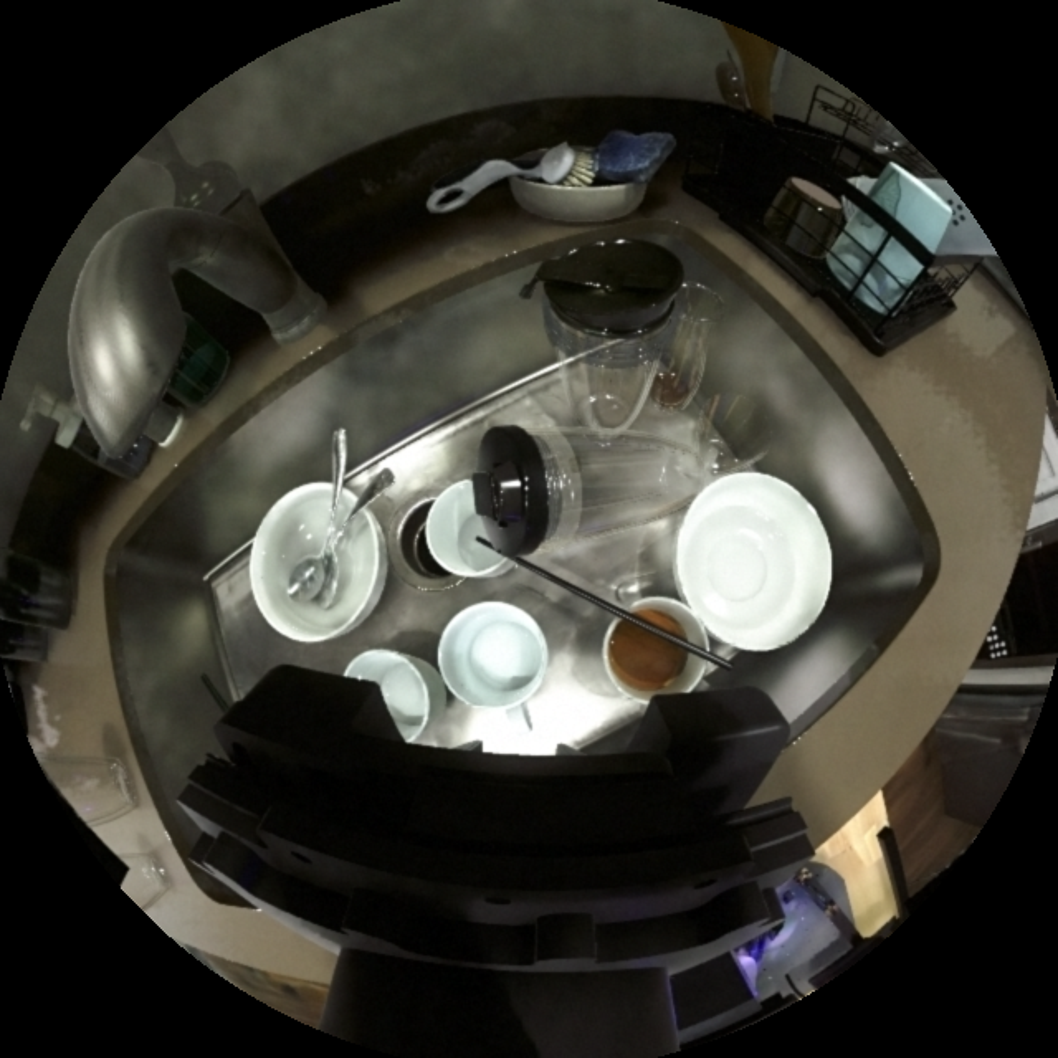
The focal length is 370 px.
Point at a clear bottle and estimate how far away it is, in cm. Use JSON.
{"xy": [609, 462], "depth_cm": 25.9}
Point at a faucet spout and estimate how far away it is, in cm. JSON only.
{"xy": [152, 339], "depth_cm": 5.6}
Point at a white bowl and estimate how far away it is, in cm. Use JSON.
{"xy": [743, 586], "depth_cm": 32.3}
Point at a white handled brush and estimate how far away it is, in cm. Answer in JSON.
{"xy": [562, 161], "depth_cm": 21.3}
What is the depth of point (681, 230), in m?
0.26
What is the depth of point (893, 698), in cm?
14.0
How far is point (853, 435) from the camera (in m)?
0.22
